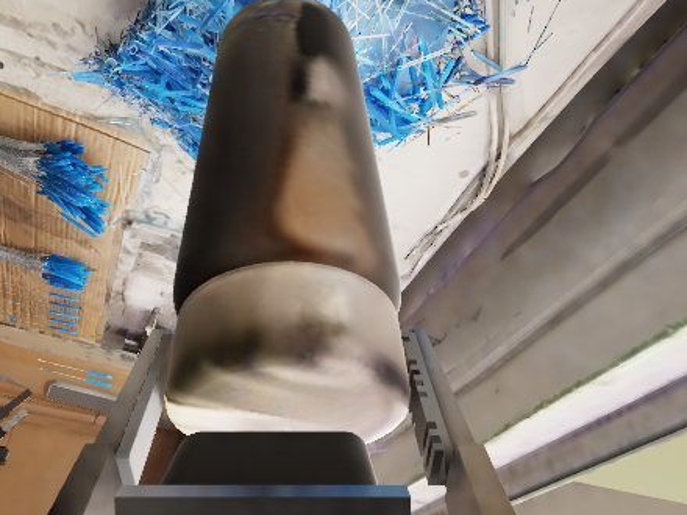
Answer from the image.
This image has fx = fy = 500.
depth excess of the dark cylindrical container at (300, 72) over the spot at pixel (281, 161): 37mm.
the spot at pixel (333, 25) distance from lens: 233mm.
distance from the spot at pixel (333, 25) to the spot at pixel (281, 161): 114mm.
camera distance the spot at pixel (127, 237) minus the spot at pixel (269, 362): 507mm.
